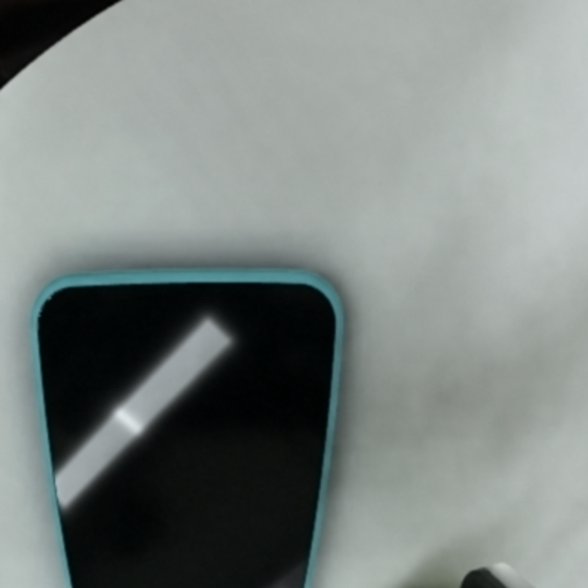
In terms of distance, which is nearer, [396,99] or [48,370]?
[48,370]

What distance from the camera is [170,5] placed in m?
0.09

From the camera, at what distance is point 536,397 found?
0.13 metres

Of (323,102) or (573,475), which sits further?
(573,475)

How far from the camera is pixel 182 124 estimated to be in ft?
0.32

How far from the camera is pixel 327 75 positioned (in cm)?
10.3

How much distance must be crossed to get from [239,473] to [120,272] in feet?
0.18

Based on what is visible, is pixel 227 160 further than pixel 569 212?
No

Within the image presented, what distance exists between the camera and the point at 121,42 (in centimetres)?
9.2

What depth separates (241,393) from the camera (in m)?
0.10

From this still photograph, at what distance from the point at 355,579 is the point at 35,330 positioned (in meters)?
0.12

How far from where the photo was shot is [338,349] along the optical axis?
0.10 m

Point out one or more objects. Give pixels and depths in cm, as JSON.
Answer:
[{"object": "phone", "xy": [178, 526], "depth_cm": 9.7}]

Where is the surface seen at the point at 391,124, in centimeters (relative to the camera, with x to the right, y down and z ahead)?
(2.6, -4.3, 10.8)

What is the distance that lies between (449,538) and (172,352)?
4.32 inches

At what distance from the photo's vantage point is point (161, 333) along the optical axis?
0.298 ft

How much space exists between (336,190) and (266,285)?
0.03 meters

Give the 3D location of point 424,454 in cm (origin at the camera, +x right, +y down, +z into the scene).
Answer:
(3.9, 4.4, 12.1)
